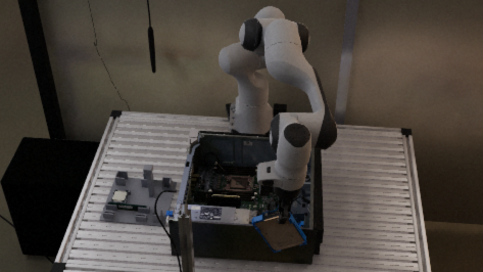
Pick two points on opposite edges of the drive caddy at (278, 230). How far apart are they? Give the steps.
Real size ≈ 11.6 cm
Opposite edges: (261, 235), (299, 225)
Apparent size = √((299 - 261)² + (235 - 225)²) = 39 px
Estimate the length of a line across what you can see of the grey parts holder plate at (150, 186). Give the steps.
Real size ≈ 20.9 cm
Opposite edges: (130, 223), (151, 164)
Apparent size = √((151 - 130)² + (223 - 164)²) = 63 px
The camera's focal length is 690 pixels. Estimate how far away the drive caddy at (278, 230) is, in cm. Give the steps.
Depth = focal length × real size / apparent size = 690 × 11.6 / 39 = 205.2 cm
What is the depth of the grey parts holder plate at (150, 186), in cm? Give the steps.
Depth = focal length × real size / apparent size = 690 × 20.9 / 63 = 228.9 cm
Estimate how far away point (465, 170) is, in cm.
314.1
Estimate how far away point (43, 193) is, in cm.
291.7
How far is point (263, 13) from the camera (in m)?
2.193
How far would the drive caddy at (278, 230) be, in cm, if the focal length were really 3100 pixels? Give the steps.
Depth = focal length × real size / apparent size = 3100 × 11.6 / 39 = 922.1 cm
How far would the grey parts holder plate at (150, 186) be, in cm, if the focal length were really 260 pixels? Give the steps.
Depth = focal length × real size / apparent size = 260 × 20.9 / 63 = 86.3 cm
